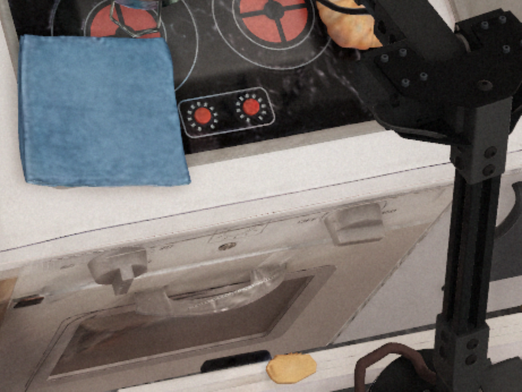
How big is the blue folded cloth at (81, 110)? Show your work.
Physical size ≈ 11.3 cm
Opposite edges: (18, 110), (177, 110)
Size in pixels = 177 - 18 = 159 px
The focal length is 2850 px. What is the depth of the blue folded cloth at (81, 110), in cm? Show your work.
Distance from the camera = focal length · physical size / size in pixels = 2850 · 11.3 / 159 = 202.5 cm
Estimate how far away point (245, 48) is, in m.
2.050
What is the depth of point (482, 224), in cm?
172.9
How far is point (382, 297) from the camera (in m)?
2.347
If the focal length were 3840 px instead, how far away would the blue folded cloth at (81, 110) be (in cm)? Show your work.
Distance from the camera = focal length · physical size / size in pixels = 3840 · 11.3 / 159 = 272.9 cm
